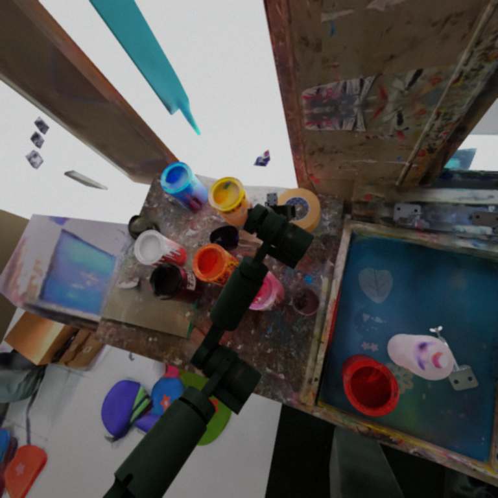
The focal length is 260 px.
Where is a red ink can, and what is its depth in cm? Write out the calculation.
Position in the image: (381, 386)
Edges: (341, 368), (396, 404)
Apparent size = √((396 − 341)² + (404 − 368)²) = 66 px
Real size ≈ 15.0 cm
Distance from the camera = focal length × real size / apparent size = 260 × 15.0 / 66 = 59.1 cm
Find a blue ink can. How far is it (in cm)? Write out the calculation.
Position in the image: (194, 196)
Edges: (167, 166), (200, 208)
Apparent size = √((200 − 167)² + (208 − 166)²) = 53 px
Real size ≈ 18.3 cm
Distance from the camera = focal length × real size / apparent size = 260 × 18.3 / 53 = 89.8 cm
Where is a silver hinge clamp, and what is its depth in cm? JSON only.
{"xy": [463, 382], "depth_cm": 63.4}
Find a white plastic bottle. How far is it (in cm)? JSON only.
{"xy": [415, 356], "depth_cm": 51.3}
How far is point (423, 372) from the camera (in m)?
0.506
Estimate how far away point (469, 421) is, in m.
0.630
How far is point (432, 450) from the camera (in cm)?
61.0
